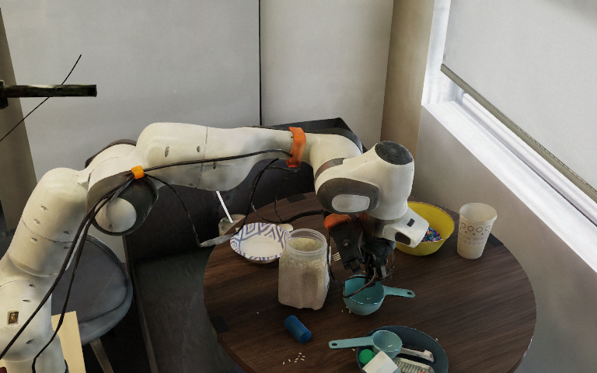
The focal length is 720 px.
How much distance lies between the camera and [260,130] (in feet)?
4.316

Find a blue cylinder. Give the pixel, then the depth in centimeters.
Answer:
[291,325], 151.2 centimeters

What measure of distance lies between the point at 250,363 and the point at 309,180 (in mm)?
1509

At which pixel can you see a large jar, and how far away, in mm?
(298, 262), 1531 mm

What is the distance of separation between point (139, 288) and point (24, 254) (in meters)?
1.470

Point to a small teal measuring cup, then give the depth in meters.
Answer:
(376, 340), 1.450 meters

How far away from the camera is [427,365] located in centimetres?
138.9

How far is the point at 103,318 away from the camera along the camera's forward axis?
2.485m

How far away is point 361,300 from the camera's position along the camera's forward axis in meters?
1.611

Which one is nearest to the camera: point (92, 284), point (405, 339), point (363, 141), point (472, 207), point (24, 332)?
point (24, 332)

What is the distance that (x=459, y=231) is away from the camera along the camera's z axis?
1.743 metres

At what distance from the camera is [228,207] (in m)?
2.852

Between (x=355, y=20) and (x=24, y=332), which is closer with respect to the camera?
(x=24, y=332)

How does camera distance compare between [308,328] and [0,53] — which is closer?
[308,328]

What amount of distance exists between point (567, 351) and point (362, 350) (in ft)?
3.631

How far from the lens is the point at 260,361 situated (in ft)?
4.783

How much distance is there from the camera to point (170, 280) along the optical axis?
2730 millimetres

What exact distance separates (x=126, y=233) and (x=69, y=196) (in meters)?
0.119

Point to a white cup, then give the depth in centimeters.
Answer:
[470, 244], 173.4 centimeters

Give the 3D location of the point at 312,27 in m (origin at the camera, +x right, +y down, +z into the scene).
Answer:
(0.059, -0.653, 2.962)

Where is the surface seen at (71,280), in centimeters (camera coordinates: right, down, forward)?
(-36.5, 15.1, 116.1)
